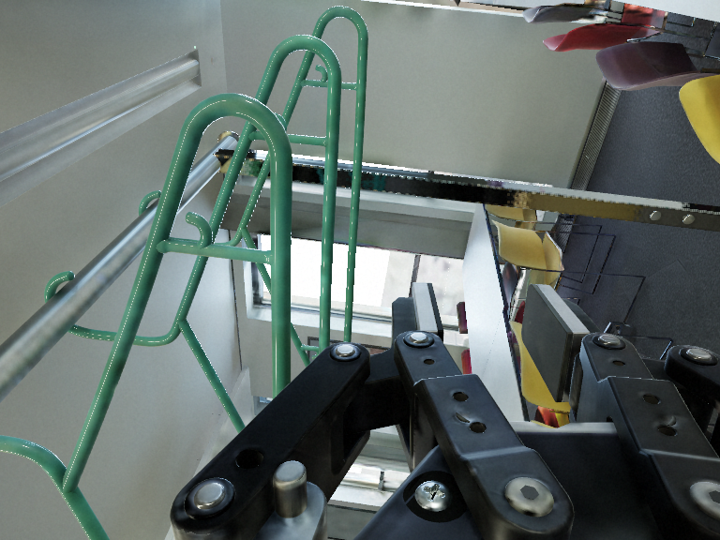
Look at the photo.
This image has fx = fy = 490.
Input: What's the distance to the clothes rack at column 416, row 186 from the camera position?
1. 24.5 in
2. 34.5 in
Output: 1
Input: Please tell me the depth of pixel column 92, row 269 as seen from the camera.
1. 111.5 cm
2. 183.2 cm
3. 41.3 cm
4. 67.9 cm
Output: 3
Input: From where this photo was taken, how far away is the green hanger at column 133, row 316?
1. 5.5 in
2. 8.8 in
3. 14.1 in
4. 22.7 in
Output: 2
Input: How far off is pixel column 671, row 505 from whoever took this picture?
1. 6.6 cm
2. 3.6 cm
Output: 1
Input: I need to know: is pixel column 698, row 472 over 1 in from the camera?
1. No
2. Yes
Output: 2
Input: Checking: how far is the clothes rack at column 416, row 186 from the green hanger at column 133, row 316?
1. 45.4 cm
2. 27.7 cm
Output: 1
